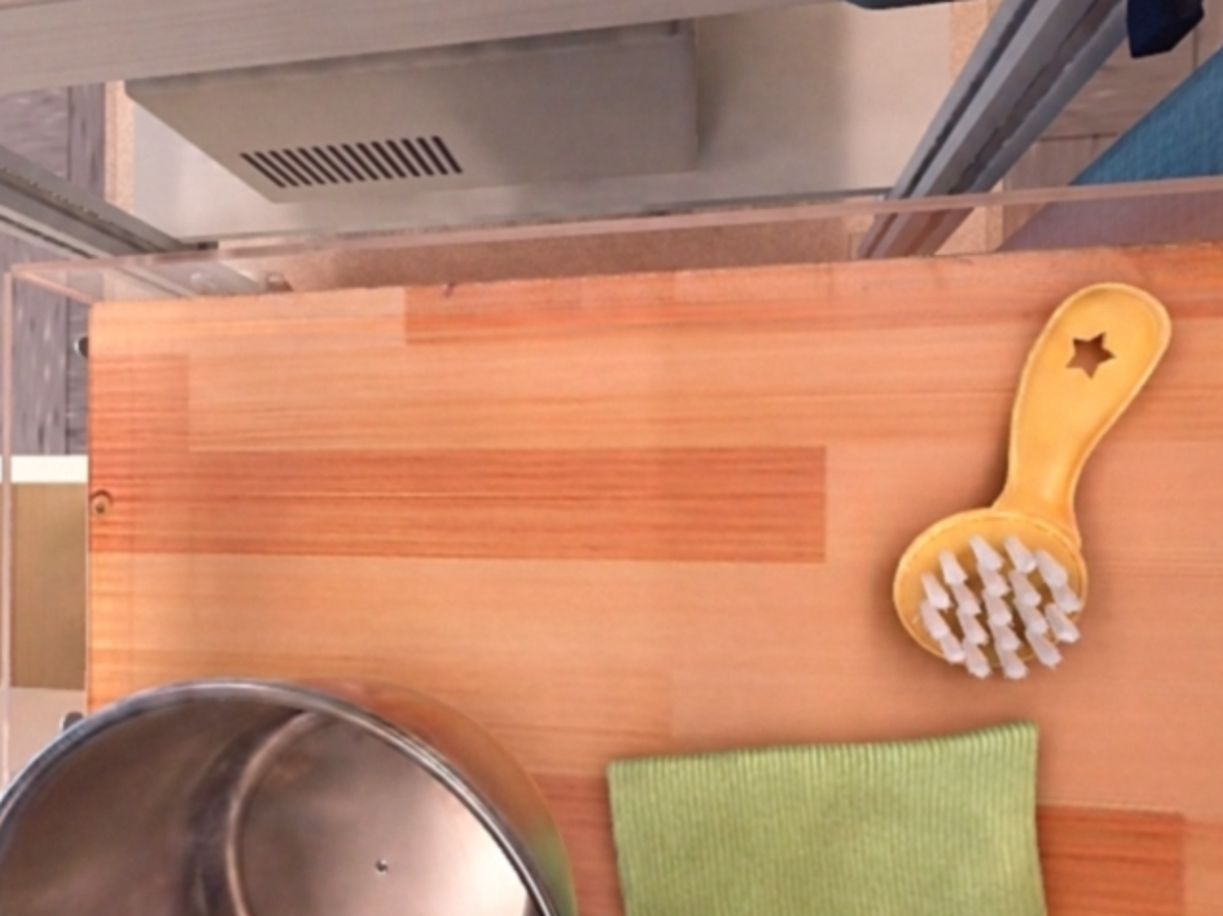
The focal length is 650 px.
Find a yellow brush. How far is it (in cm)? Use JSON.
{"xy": [1034, 593], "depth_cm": 13.6}
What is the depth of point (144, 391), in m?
0.197
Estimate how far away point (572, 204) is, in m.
0.508
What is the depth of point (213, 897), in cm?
16.0
